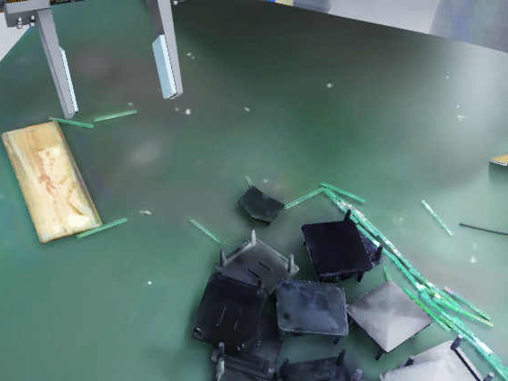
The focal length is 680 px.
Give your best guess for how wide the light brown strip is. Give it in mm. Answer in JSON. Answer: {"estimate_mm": 45}
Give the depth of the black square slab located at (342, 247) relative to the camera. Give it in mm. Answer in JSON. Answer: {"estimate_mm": 462}
